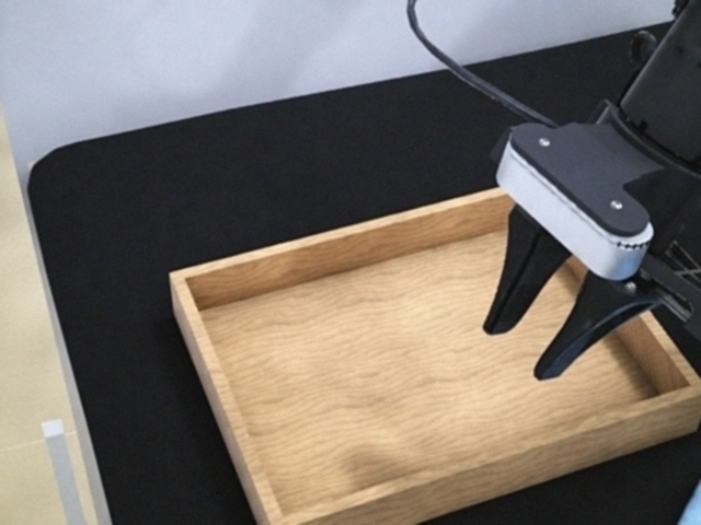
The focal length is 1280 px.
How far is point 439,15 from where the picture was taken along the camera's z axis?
1044mm

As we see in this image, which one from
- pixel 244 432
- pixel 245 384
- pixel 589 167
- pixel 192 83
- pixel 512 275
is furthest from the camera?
pixel 192 83

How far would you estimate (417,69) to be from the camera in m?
1.076

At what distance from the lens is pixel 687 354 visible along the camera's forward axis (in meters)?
0.837

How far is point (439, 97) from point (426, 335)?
0.847ft

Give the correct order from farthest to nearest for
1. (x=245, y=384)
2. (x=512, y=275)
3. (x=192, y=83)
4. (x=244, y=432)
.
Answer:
1. (x=192, y=83)
2. (x=245, y=384)
3. (x=244, y=432)
4. (x=512, y=275)

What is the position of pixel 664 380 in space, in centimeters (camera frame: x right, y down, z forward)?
(19.6, 7.3, 79.9)

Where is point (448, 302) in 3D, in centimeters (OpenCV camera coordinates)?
(6.6, 2.7, 86.2)

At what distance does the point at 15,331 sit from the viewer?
1.801 metres

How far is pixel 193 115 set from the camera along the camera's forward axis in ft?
3.378

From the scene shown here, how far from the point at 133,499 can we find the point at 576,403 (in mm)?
279

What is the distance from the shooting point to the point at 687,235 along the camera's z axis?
0.917 meters

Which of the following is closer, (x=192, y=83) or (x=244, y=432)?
(x=244, y=432)

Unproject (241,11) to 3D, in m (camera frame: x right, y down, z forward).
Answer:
(-0.083, -0.191, 0.976)

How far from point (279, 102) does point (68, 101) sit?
0.538ft

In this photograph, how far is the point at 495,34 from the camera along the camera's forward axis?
3.536 ft

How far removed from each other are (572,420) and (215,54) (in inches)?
16.10

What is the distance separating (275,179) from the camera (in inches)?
37.53

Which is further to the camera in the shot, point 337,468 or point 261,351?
point 261,351

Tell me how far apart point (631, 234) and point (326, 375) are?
0.328 metres

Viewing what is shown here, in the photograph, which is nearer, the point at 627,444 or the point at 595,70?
the point at 627,444

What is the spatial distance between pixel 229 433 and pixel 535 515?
18.5cm

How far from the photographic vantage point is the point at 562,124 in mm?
1003
